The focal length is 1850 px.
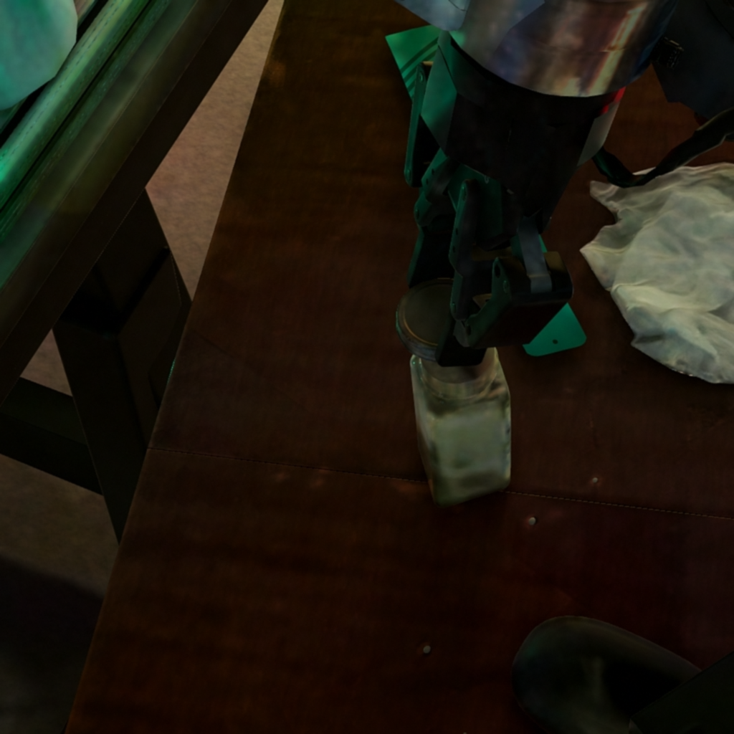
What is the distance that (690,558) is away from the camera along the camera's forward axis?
35.66 inches

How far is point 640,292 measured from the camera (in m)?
0.981

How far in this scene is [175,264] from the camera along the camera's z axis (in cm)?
132.4

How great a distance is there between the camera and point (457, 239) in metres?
0.771

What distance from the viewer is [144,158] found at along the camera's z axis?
1204mm

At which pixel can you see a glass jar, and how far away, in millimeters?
(462, 397), 857 millimeters

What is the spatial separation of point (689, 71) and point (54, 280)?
528mm

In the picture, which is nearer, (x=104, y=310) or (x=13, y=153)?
(x=13, y=153)

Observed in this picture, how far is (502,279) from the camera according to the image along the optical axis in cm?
74.0

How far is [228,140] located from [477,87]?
1.444 metres

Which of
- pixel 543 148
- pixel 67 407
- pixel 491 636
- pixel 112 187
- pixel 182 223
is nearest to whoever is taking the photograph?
pixel 543 148

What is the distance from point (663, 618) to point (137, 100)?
1.577 feet

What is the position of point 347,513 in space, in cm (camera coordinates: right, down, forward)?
(-1.0, 7.4, 93.5)

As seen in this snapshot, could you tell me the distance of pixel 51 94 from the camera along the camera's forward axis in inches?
43.14

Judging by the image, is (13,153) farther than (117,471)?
No

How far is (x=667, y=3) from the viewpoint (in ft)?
2.190

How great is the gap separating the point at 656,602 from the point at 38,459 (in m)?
0.824

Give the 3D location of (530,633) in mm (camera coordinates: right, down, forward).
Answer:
(77, 125, 867)
